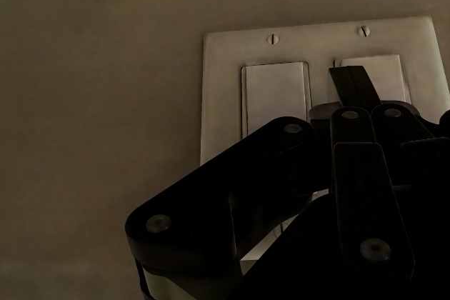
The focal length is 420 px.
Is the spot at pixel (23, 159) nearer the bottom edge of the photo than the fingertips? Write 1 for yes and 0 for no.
1
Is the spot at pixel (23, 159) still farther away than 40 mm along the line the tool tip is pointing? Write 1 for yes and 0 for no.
0
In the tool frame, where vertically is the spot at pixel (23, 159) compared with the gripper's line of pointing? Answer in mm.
45 mm down
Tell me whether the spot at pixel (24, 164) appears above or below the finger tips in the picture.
below
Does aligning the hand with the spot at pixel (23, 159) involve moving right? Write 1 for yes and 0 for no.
0
